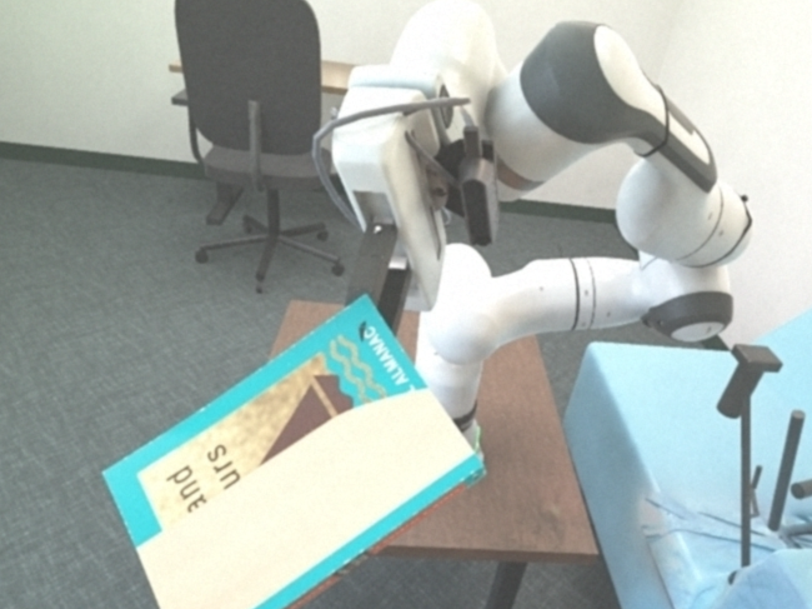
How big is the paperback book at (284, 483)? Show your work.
Actual size ≈ 19.6 cm
Edges: (148, 577), (427, 386)
Size in the image = √((427 - 148)² + (577 - 386)²) = 338 px
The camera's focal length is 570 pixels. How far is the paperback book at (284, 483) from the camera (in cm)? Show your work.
Distance = focal length · actual size / size in the image = 570 · 19.6 / 338 = 33.1 cm
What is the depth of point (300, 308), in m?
1.412
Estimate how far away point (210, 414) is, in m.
0.367
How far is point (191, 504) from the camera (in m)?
0.347
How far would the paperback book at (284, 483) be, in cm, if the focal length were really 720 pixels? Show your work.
Distance = focal length · actual size / size in the image = 720 · 19.6 / 338 = 41.8 cm
